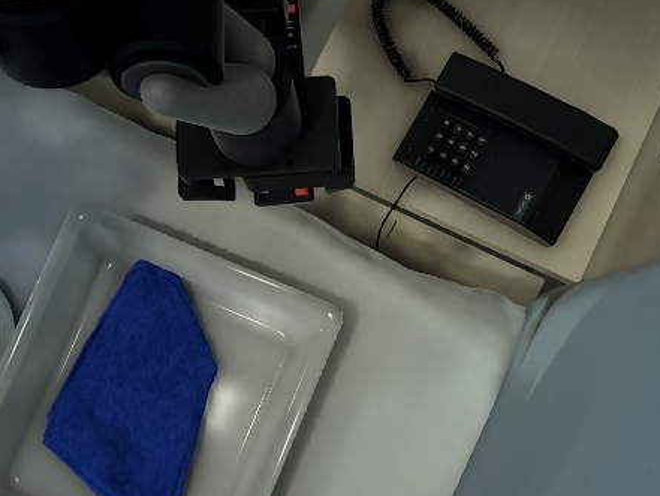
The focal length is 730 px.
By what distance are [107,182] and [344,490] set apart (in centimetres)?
33.5

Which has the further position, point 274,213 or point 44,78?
point 274,213

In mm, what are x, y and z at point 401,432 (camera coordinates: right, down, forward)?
(60, 153, 607)

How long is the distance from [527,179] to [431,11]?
0.765 feet

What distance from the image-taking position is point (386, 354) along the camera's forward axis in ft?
2.024

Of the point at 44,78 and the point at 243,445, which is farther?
the point at 243,445

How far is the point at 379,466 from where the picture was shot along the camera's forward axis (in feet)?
1.987

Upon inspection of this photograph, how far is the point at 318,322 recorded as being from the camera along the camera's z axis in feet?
1.934

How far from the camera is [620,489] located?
0.274m

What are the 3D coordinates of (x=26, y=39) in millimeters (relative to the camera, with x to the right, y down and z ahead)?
(-132, -91, 325)

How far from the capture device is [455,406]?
60.7 centimetres

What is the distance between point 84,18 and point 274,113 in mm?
120

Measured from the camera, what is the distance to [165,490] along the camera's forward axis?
0.598 m

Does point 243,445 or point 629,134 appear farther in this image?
point 629,134

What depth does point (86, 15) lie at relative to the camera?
330 millimetres

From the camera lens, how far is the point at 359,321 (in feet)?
2.043

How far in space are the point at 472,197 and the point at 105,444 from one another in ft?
1.417

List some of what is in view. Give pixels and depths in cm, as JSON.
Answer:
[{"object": "blue cloth", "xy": [104, 403], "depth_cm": 61.0}, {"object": "black desk phone", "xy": [455, 132], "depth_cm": 78.7}, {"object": "black telephone", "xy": [455, 80], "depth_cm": 77.9}]
